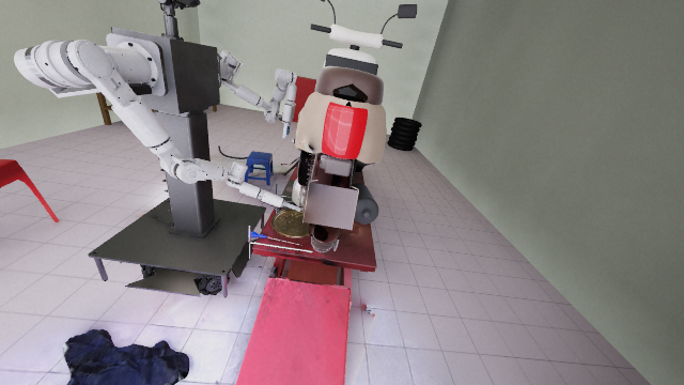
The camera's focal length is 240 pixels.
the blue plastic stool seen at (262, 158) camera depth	2.285 meters
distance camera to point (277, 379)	0.940 meters
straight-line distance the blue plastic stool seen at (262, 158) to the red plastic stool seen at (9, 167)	1.438 meters
